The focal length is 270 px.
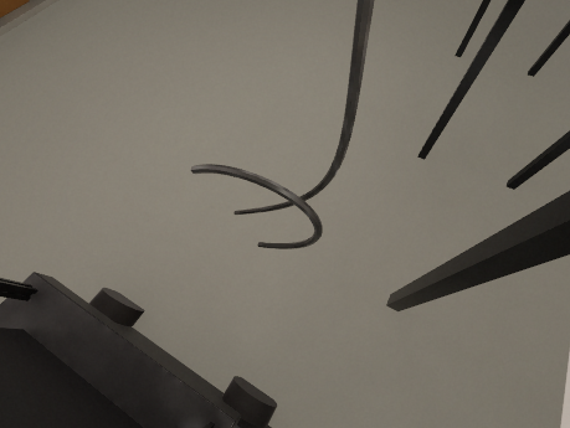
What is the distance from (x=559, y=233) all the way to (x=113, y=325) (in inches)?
34.10

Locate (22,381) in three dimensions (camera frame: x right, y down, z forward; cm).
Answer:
(-44.9, 29.5, 51.6)

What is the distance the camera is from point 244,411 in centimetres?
65.7

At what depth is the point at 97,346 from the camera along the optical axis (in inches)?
25.79

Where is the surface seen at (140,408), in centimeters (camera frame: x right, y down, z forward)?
(-29.0, 40.9, 58.9)

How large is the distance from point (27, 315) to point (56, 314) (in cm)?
6.7

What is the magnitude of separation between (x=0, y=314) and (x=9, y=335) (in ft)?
0.407

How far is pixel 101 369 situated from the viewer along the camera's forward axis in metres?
0.633

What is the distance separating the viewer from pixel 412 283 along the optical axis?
642 millimetres

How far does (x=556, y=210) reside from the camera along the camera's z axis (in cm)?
24.8

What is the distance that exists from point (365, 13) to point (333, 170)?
128 millimetres

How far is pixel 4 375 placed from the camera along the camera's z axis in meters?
0.506

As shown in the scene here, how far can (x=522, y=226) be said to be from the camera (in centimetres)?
29.5

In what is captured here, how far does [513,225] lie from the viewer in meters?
0.315

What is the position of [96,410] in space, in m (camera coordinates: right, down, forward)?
(-0.349, 0.375, 0.546)

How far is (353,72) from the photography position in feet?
0.490
